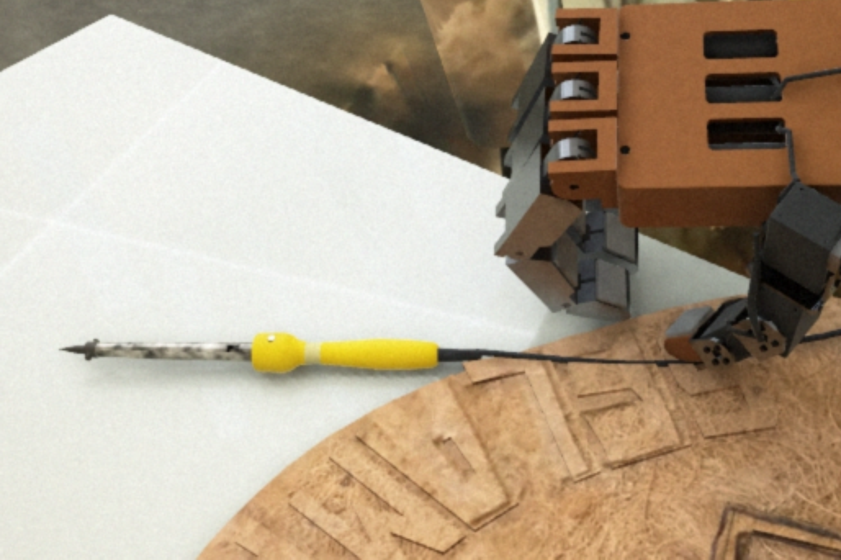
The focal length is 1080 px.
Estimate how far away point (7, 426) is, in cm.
61.6
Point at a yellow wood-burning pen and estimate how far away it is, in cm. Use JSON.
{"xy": [278, 357], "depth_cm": 61.9}
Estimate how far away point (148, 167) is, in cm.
79.5
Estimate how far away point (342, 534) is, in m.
0.538
